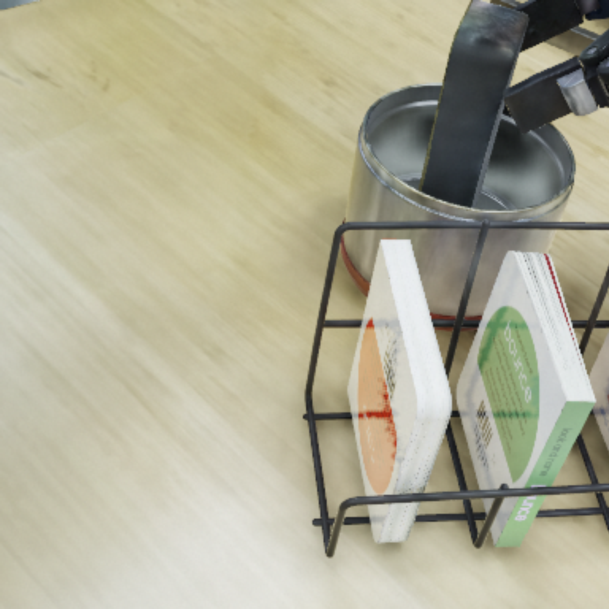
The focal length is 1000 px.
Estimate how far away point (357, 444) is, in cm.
46.5
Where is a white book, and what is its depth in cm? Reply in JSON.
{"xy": [501, 411], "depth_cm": 43.6}
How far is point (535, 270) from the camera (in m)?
0.424
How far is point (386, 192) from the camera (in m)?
0.489
